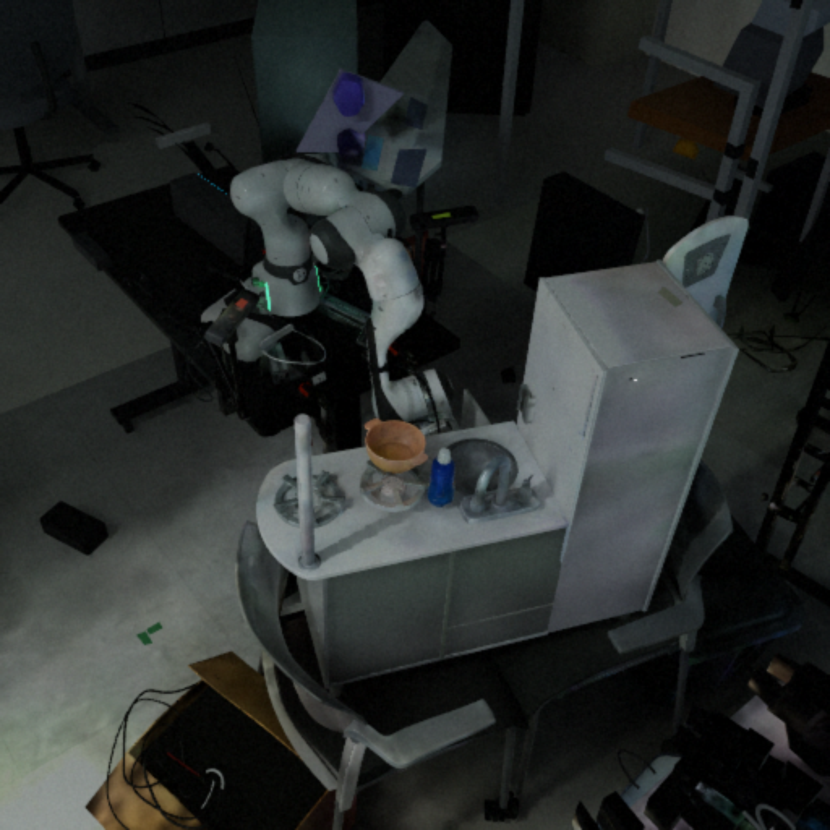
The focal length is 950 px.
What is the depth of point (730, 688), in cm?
258.3
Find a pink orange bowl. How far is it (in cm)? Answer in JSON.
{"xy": [396, 454], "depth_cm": 191.2}
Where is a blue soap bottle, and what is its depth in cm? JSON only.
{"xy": [438, 483], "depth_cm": 180.0}
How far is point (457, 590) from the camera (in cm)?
189.5
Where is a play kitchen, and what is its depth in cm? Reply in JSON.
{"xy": [602, 346], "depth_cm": 164.2}
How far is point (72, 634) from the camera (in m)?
2.653
